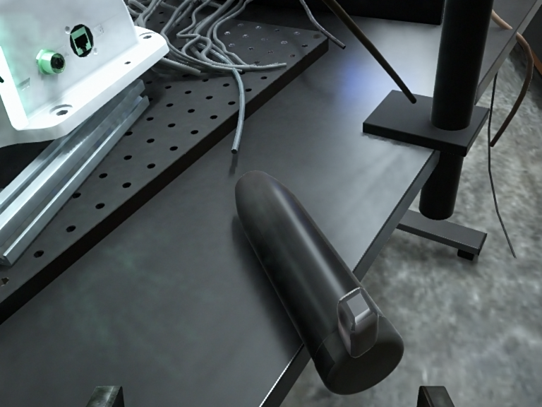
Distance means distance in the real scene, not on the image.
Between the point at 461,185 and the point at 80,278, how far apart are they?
4.775 feet

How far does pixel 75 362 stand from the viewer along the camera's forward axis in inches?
10.11

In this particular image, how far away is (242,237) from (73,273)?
10.9cm

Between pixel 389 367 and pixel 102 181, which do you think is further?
pixel 102 181

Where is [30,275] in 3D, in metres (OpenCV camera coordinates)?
(-0.144, 0.043, 0.290)

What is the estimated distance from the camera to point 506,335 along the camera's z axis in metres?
1.131

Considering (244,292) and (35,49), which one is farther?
(35,49)

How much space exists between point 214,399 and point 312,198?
15.4 cm

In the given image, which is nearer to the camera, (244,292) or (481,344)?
(244,292)

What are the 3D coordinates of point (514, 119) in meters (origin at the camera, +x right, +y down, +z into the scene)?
(0.914, -0.316, 1.818)

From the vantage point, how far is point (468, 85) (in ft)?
1.121

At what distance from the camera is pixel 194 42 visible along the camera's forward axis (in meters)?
0.494

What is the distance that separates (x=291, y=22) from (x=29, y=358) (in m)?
0.475

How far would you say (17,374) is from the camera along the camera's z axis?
0.837 feet

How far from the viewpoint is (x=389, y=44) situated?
0.515m

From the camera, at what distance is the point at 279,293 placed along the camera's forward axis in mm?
249

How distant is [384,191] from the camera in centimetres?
33.6
